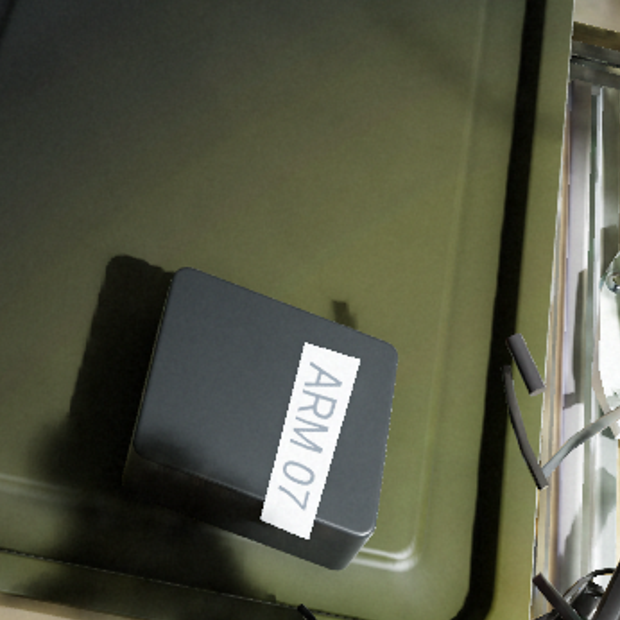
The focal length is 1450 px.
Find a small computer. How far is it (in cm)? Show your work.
Location: (296, 416)
Endpoints: (147, 375), (383, 464)
Size in the image = sqrt((383 - 147)^2 + (464 - 375)^2) = 252 px
Physical size ≈ 11.8 cm
Depth = focal length * physical size / size in the image = 1450 * 11.8 / 252 = 67.9 cm
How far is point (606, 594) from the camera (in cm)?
79.9
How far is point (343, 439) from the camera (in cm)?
68.2
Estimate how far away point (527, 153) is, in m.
0.855
